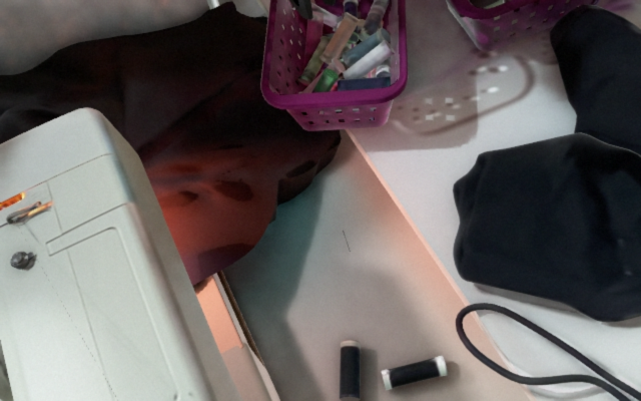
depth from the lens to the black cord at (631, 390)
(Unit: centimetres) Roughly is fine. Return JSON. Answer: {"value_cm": 51}
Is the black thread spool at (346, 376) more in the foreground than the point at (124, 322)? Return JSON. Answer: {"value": false}
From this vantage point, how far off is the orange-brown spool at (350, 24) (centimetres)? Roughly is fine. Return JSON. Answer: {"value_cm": 68}
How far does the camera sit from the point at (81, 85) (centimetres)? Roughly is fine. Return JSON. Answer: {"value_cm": 72}
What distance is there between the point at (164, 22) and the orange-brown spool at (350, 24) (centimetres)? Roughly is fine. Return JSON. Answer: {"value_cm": 26}
